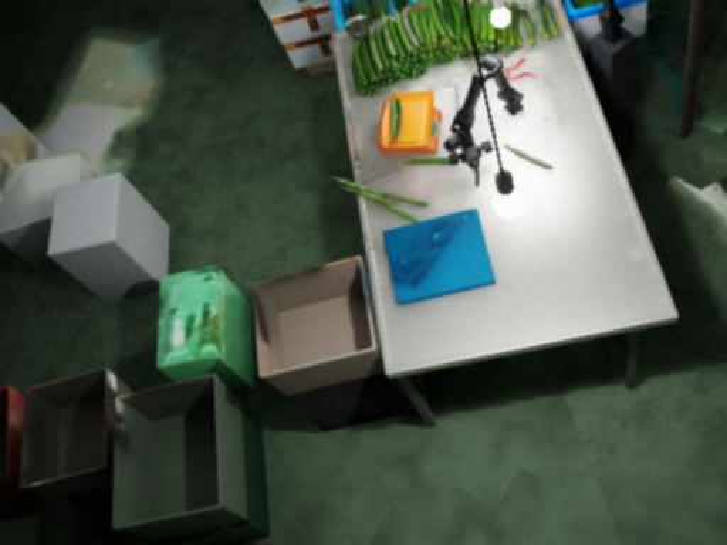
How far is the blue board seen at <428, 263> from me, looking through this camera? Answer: 3.34 metres
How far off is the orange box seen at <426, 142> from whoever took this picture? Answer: 3.53 metres
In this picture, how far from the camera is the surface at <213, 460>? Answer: 3.76 metres
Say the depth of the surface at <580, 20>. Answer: 3.87 metres
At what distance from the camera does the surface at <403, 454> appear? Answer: 3.86 metres
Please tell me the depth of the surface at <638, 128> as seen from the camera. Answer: 4.37 metres
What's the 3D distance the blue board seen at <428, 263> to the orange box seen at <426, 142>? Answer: 0.56 metres
